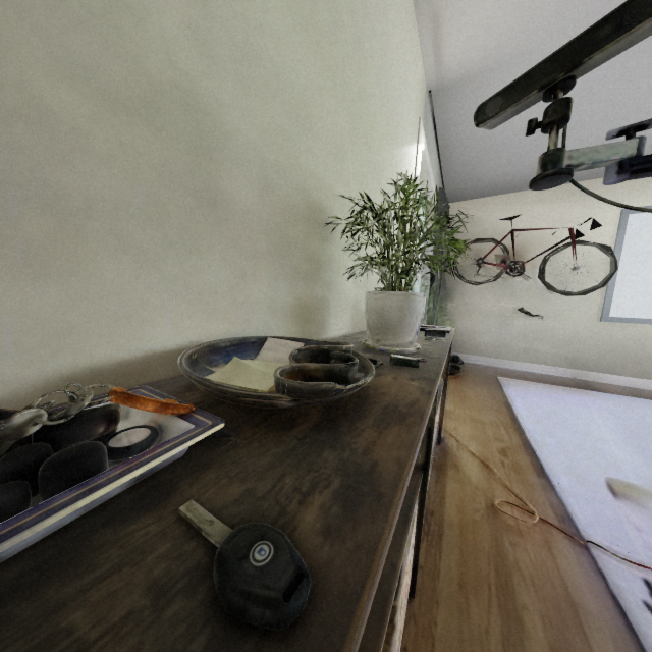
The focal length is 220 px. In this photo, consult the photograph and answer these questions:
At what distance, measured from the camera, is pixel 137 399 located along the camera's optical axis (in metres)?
0.175

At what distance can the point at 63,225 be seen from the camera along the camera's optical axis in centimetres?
24.9

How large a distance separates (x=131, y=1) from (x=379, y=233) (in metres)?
0.521

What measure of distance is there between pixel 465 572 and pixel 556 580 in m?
0.299

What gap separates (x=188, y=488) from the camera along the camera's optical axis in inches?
5.88

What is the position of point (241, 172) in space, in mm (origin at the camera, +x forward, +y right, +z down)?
(431, -166, -302)

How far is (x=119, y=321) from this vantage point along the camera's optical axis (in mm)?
298

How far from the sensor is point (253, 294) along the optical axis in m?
0.484

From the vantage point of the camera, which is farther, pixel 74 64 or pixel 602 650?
pixel 602 650

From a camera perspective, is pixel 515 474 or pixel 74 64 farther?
pixel 515 474

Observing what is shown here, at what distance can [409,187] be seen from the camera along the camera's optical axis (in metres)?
0.551

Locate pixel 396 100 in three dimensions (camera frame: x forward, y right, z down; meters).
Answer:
(1.148, 0.371, -1.184)

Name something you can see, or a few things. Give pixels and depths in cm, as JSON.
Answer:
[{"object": "potted plant", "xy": [383, 309], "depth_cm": 57.6}, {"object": "pale yellow paper note", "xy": [240, 374], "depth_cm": 31.4}, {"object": "black car key", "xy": [248, 561], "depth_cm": 9.9}, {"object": "storage bowl", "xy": [323, 380], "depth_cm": 27.7}]

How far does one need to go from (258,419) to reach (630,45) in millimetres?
569

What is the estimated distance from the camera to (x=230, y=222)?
0.422m

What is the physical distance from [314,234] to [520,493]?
1519mm

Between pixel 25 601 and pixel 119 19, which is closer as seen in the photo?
pixel 25 601

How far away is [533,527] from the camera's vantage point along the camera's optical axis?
902mm
